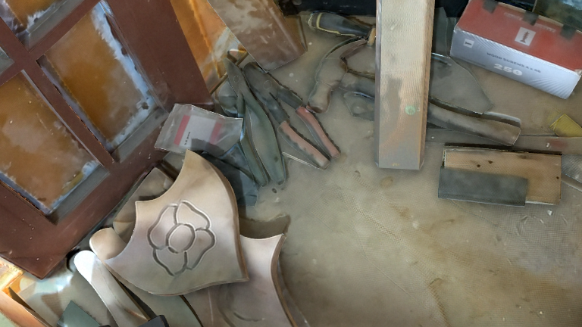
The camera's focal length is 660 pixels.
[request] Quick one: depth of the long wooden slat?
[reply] 33.7 inches.
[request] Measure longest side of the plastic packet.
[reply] 4.4 inches.
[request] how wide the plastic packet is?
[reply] 2.4 inches.
